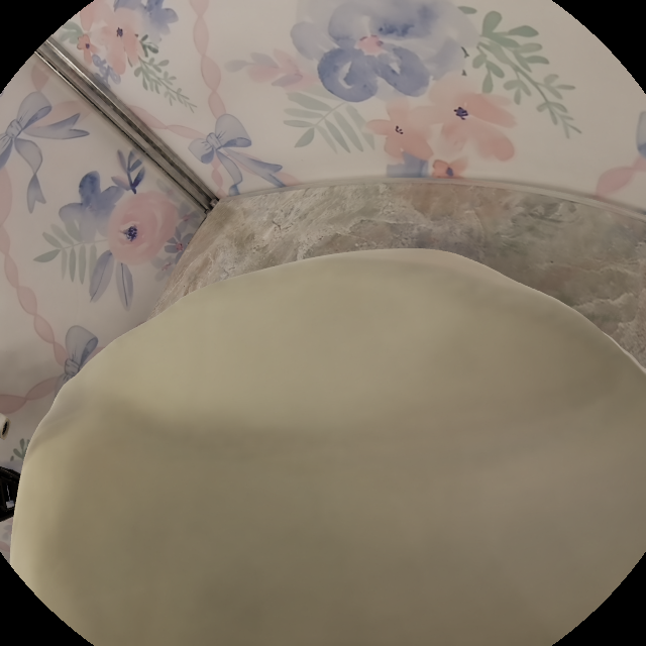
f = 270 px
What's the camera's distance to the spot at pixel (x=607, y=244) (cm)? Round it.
about 12 centimeters

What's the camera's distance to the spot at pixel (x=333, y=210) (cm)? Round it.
about 27 centimeters

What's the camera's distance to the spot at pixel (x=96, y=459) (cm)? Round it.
about 5 centimeters

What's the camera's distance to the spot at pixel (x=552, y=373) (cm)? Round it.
about 4 centimeters

